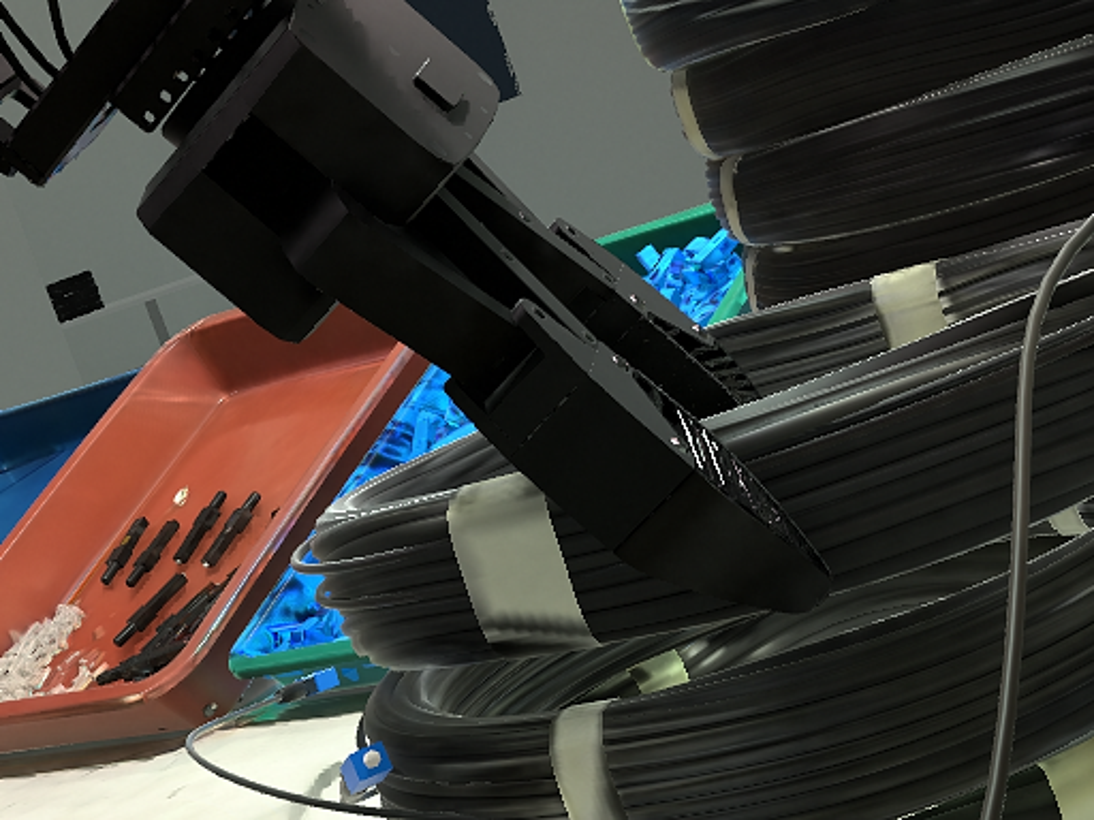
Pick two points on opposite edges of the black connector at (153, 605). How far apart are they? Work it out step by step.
Real size ≈ 5.6 cm
Edges: (115, 644), (185, 574)
Size in the image = sqrt((185 - 115)^2 + (644 - 574)^2) = 99 px
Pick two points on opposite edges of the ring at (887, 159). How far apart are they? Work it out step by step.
Real size ≈ 3.8 cm
Edges: (897, 104), (933, 216)
Size in the image = sqrt((933 - 897)^2 + (216 - 104)^2) = 118 px
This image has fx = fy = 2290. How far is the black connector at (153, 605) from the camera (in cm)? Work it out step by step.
Distance = focal length * real size / size in the image = 2290 * 5.6 / 99 = 129.5 cm
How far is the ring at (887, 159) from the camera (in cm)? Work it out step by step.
Distance = focal length * real size / size in the image = 2290 * 3.8 / 118 = 73.7 cm
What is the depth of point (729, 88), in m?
0.79
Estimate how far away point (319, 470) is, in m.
1.18
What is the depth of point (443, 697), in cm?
66.7
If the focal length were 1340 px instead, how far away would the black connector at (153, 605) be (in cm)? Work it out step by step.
Distance = focal length * real size / size in the image = 1340 * 5.6 / 99 = 75.8 cm
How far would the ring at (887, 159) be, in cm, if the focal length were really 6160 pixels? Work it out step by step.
Distance = focal length * real size / size in the image = 6160 * 3.8 / 118 = 198.4 cm
